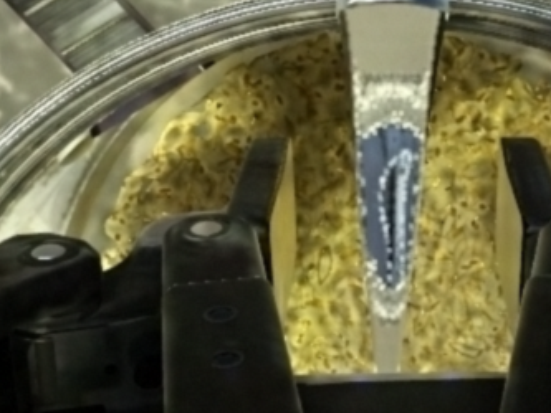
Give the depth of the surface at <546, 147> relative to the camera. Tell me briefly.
About 24.8 cm from the camera.
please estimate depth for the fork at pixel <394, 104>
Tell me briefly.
Looks like 17.3 cm.
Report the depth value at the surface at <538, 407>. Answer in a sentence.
I'd say 9.4 cm.
